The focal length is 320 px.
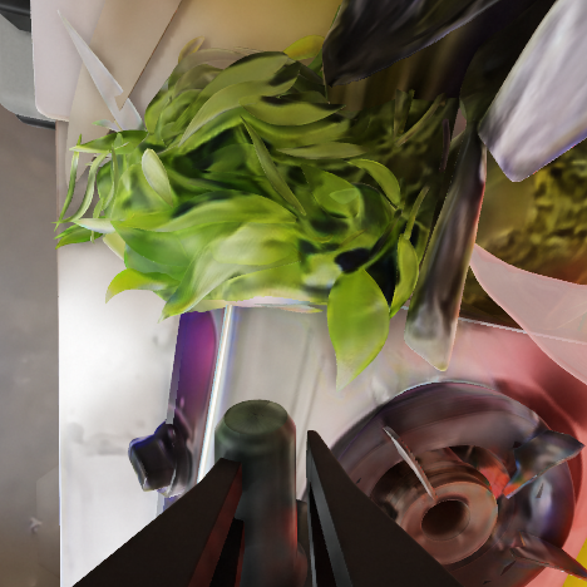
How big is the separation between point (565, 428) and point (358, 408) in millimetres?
163

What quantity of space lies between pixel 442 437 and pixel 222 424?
0.177 meters

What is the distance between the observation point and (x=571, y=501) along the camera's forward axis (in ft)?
0.793

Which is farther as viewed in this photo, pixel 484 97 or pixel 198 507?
pixel 484 97

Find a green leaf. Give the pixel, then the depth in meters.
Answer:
(203, 266), 0.161 meters

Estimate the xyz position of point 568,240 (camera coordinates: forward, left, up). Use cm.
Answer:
(21.9, -18.6, 3.6)

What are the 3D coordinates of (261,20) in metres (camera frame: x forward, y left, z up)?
(0.236, 0.024, 0.198)

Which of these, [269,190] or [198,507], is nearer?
[198,507]

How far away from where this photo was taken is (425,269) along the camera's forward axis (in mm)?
164

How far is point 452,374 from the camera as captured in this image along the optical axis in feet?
0.692

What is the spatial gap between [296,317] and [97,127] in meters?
0.201

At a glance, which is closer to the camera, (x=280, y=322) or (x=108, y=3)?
(x=280, y=322)

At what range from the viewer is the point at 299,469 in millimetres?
210

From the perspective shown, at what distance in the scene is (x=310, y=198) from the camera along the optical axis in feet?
0.550

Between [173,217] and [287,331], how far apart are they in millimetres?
89

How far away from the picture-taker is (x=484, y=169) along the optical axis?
144 mm

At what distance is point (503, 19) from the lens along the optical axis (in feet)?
0.508

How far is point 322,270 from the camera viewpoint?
0.561 ft
